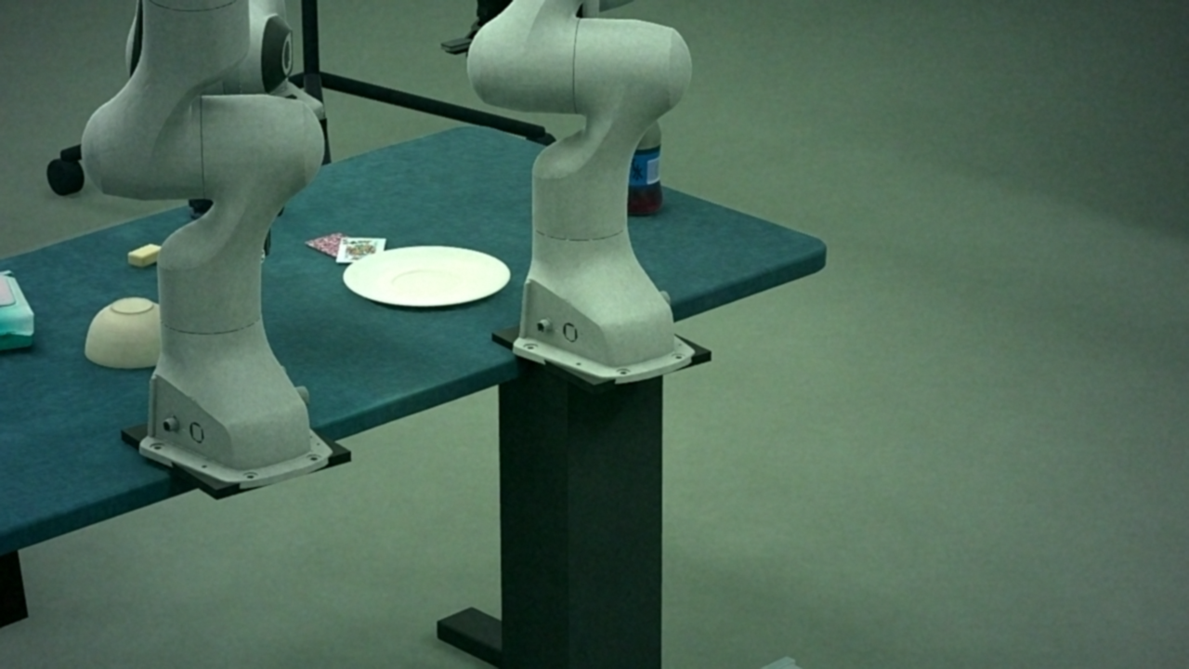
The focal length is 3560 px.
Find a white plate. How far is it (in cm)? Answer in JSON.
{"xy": [408, 272], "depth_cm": 440.8}
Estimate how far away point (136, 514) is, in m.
5.492
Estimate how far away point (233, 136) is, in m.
3.761
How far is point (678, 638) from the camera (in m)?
5.089
